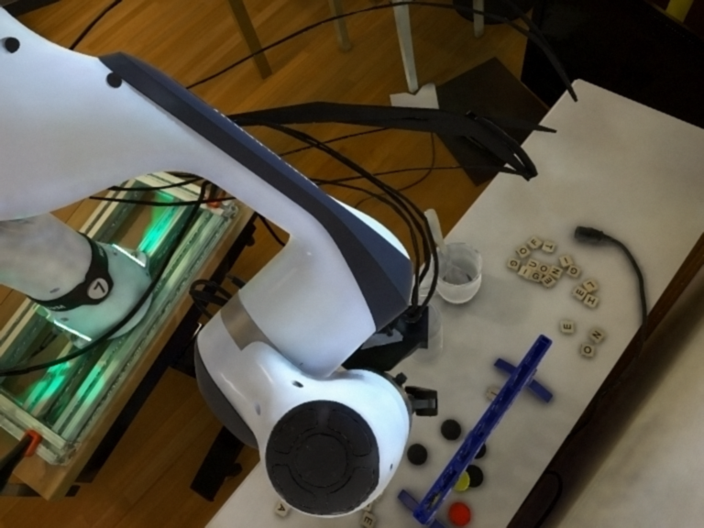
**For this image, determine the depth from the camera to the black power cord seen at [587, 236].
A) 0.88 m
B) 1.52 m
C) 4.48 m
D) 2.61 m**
A) 0.88 m

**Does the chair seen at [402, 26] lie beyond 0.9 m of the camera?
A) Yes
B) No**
A) Yes

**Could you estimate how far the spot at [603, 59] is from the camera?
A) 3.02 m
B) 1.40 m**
B) 1.40 m

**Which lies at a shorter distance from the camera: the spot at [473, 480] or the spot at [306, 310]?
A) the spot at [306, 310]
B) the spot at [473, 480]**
A) the spot at [306, 310]

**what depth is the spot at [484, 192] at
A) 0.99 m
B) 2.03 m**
A) 0.99 m

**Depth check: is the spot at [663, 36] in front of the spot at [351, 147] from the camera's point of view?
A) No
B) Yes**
B) Yes

